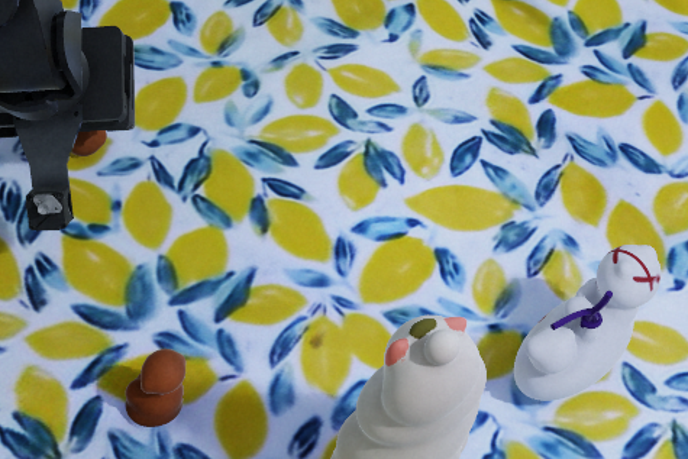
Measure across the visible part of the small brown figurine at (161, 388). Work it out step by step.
True span ≈ 3.7 cm
Edges: (127, 385), (183, 390)
Span in the image = √((183 − 127)² + (390 − 385)²) = 56 px
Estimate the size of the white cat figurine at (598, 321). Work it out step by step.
True span ≈ 12.6 cm
Edges: (525, 393), (658, 262)
Span in the image = √((658 − 525)² + (393 − 262)²) = 187 px
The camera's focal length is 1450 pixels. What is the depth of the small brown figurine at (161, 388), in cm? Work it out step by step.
Distance = focal length × true span ÷ span in the image = 1450 × 3.7 ÷ 56 = 95.8 cm
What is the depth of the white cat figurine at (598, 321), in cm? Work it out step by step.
Distance = focal length × true span ÷ span in the image = 1450 × 12.6 ÷ 187 = 97.7 cm
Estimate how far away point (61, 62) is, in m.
0.89
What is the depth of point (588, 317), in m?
0.95
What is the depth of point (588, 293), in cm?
99.2
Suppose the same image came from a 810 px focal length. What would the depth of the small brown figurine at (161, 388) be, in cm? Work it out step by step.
Distance = focal length × true span ÷ span in the image = 810 × 3.7 ÷ 56 = 53.5 cm
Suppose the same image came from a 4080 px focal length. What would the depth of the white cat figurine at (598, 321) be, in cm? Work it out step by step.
Distance = focal length × true span ÷ span in the image = 4080 × 12.6 ÷ 187 = 274.9 cm
